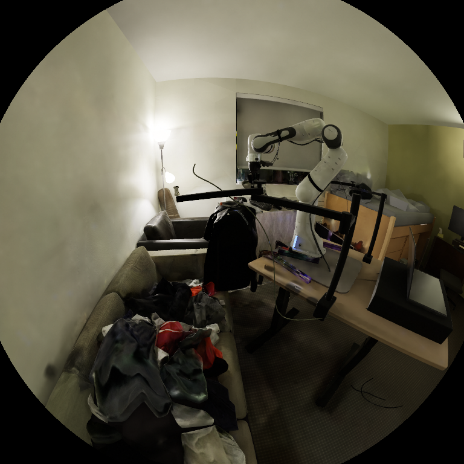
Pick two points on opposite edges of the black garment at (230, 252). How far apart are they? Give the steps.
Actual size: about 71.2 cm
Edge pixels: (230, 200), (230, 290)
Size in pixels = 290 - 200 = 90 px
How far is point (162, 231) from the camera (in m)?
1.826
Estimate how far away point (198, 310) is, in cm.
98.9
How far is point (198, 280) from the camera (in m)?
1.288
